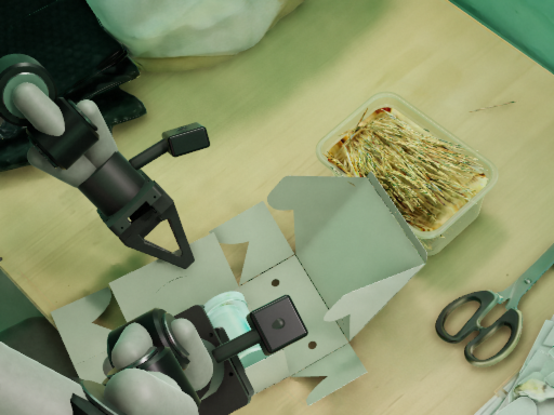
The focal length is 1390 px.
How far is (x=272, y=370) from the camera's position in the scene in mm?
1389

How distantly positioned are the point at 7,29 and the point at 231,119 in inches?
11.55

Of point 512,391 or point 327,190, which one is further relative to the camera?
point 327,190

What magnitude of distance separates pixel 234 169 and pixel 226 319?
9.04 inches

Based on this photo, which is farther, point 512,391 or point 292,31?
point 292,31

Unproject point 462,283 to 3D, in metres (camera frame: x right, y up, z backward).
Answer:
(0.195, -0.080, -1.459)

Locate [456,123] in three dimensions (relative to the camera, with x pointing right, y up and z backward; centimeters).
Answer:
(20.3, 9.5, -157.7)

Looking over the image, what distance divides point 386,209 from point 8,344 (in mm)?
493

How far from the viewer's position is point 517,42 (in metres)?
1.62

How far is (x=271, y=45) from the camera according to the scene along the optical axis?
1.68 metres

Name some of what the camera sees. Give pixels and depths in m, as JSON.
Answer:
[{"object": "black handled scissors", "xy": [483, 298], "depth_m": 1.435}, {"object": "pale grey cardboard box", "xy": [366, 271], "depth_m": 1.423}, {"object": "clear plastic tub", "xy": [392, 99], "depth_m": 1.524}, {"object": "flat pale sheet", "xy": [537, 358], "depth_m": 1.384}]

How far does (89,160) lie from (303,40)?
382 mm

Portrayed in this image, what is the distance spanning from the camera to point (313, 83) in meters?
1.64

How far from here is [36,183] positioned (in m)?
1.60

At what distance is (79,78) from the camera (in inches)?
63.38

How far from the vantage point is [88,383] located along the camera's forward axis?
32.91 inches

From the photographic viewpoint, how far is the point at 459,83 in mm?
1608

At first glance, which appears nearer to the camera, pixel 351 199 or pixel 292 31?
pixel 351 199
